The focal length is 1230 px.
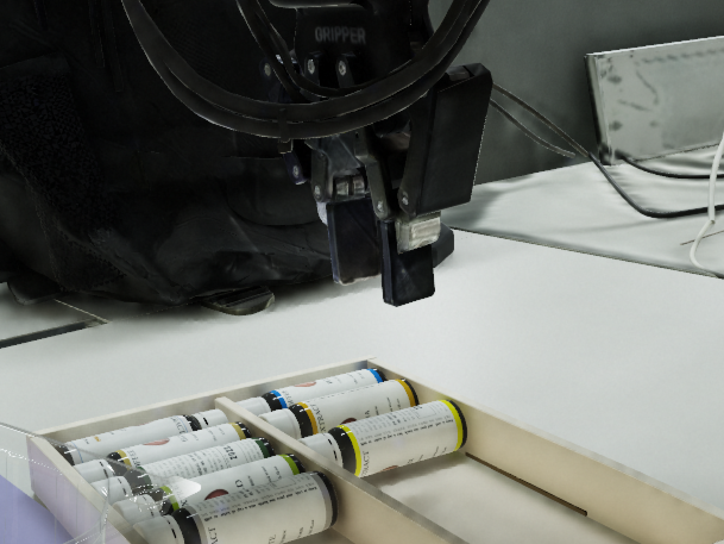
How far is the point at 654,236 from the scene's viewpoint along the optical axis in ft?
3.175

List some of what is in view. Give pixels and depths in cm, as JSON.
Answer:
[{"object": "bottle", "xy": [419, 439], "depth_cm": 53.5}]

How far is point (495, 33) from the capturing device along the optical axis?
4.045 feet

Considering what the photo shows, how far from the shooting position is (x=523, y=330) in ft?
2.436

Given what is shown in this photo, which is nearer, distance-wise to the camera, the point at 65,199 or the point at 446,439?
the point at 446,439

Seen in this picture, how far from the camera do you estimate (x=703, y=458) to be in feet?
1.775

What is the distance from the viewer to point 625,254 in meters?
0.916

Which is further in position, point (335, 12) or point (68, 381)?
point (68, 381)

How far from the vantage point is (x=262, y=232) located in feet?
2.795

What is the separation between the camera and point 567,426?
586 mm

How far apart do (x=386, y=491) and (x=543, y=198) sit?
668 mm

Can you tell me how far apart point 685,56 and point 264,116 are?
1.042m

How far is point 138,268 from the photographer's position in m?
0.804

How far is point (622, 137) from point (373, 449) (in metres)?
0.871

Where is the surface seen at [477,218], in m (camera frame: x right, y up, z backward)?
(0.100, 0.047, -1.074)

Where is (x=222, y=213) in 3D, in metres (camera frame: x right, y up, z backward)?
(-0.096, 0.040, -0.842)

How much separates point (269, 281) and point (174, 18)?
20.0 centimetres
